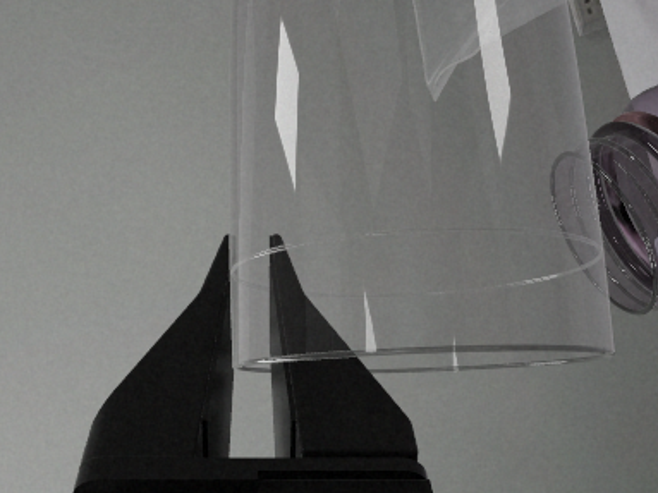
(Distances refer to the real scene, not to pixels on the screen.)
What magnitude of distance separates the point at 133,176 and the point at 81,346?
11.45 inches

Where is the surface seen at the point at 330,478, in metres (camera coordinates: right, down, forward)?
(0.000, 0.039, 0.139)

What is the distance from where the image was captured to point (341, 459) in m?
0.140

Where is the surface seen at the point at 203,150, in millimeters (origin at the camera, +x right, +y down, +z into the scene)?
(-200, -153, 1266)

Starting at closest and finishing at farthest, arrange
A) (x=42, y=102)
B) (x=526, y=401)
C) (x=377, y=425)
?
(x=377, y=425)
(x=42, y=102)
(x=526, y=401)

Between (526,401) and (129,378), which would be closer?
(129,378)

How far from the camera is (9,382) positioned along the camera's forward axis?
1.277 metres

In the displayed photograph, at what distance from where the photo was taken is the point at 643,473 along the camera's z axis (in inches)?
61.31

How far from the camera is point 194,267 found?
1.302 meters

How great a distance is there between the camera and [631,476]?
1554mm

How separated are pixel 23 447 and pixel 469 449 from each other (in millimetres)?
769

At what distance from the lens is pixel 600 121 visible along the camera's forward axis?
4.582 ft

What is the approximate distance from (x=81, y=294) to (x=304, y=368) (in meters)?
1.180

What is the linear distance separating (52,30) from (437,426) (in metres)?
0.925

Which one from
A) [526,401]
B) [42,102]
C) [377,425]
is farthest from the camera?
[526,401]

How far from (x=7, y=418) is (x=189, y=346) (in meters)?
1.255

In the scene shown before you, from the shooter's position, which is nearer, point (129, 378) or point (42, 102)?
point (129, 378)

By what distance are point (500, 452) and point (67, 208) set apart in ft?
2.846

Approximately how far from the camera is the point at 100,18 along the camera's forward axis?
1192 mm

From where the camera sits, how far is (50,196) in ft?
4.039

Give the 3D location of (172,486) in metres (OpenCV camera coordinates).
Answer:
(-0.026, 0.040, 0.135)

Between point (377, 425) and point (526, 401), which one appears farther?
point (526, 401)

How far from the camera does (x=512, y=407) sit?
1474 millimetres
